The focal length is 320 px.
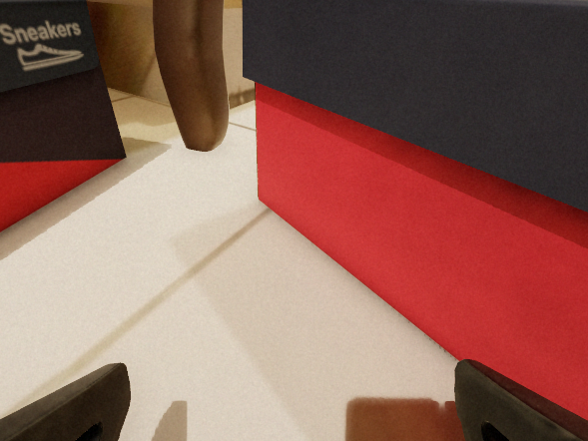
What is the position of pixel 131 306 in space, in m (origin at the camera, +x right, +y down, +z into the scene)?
(-0.076, 0.040, 0.150)

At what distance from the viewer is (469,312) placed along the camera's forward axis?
0.400 ft

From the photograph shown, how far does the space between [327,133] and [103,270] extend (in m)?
0.134

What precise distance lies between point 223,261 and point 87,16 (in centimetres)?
18.5

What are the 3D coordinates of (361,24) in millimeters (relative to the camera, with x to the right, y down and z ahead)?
(23, -68, 112)

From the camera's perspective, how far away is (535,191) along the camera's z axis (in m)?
0.087

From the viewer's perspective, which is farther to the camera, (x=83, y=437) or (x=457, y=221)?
(x=457, y=221)

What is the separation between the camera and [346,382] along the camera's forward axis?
12.6 centimetres

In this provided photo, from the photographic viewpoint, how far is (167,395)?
119mm

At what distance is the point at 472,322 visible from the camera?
4.82 inches

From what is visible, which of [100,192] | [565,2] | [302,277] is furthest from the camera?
[100,192]

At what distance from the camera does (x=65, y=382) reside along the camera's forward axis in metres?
0.121

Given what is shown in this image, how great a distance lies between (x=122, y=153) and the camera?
10.46 inches

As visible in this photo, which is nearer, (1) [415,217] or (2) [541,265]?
(2) [541,265]

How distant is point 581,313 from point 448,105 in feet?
0.230

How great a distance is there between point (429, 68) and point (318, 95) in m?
0.051

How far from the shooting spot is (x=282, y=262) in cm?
17.8

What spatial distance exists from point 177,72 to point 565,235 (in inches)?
10.21

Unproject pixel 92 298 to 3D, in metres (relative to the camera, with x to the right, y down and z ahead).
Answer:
(-0.096, 0.037, 0.153)

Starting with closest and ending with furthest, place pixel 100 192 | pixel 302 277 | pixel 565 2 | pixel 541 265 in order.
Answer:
pixel 565 2
pixel 541 265
pixel 302 277
pixel 100 192

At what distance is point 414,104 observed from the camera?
0.348ft

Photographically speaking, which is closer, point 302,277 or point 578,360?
point 578,360

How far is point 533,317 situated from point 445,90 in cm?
7.6
